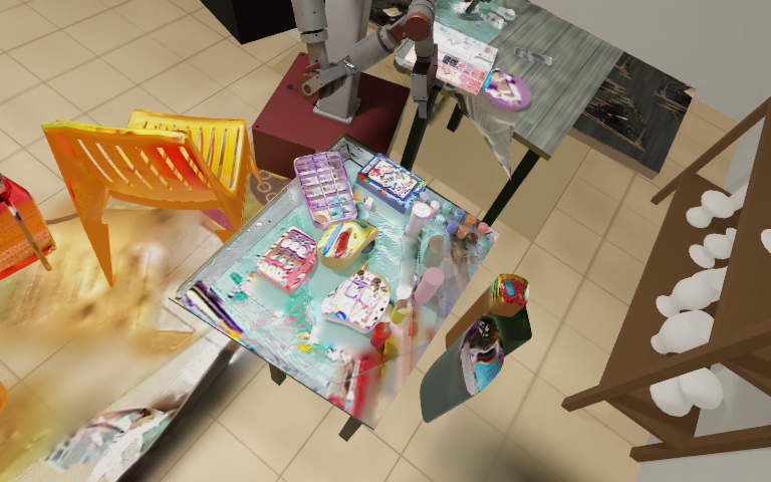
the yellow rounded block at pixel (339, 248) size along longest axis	18 cm.
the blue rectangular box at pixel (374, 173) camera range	141 cm.
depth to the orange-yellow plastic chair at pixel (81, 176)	126 cm.
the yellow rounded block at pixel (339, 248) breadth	12 cm.
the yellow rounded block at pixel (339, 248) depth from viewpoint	119 cm.
